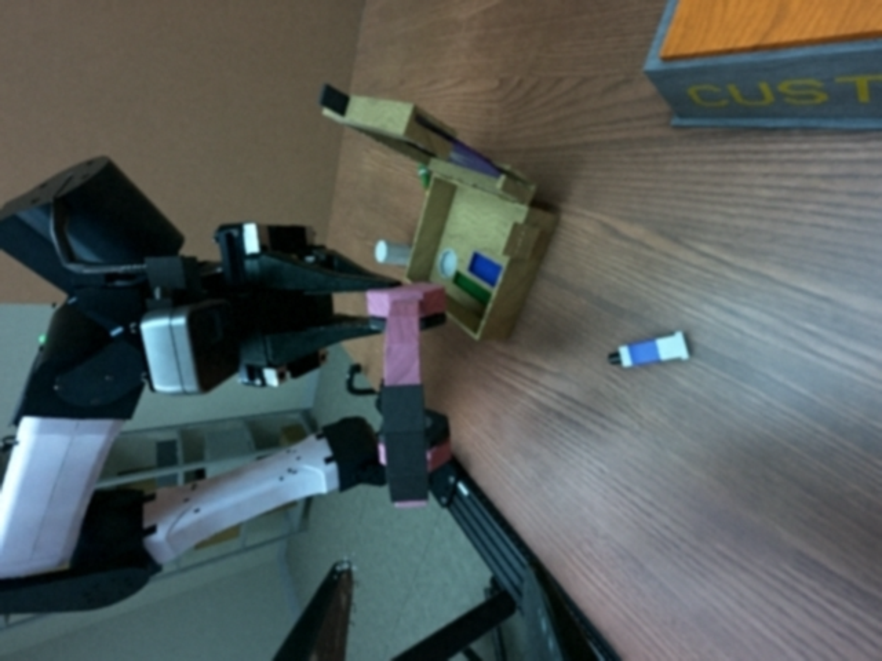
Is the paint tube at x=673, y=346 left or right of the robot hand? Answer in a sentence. In the photo, the paint tube at x=673, y=346 is found to the right of the gripper.
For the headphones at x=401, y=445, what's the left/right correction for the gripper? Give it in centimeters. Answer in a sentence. Taken left-right from the claw, the headphones at x=401, y=445 is located 1.4 cm left.
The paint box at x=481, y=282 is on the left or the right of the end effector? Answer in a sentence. From the hand's current position, the paint box at x=481, y=282 is to the right.
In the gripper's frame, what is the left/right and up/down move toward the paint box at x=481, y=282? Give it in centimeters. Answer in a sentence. The alignment correction needed for the paint box at x=481, y=282 in the gripper's frame is 5.3 cm right and 5.1 cm down.
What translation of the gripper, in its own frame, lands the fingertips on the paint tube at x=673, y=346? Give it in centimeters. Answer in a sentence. In the end effector's own frame, reaching the paint tube at x=673, y=346 takes a move of 19.2 cm right, 4.2 cm down and 20.9 cm forward.
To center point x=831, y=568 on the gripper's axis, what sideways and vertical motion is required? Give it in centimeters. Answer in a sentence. To center point x=831, y=568 on the tool axis, the gripper moves 25.5 cm right and 14.1 cm down.
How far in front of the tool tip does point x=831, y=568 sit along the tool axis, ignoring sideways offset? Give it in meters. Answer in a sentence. Only counting the approach direction, point x=831, y=568 is forward of the fingertip plane by 0.090 m.
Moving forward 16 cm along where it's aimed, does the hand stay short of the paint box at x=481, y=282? yes
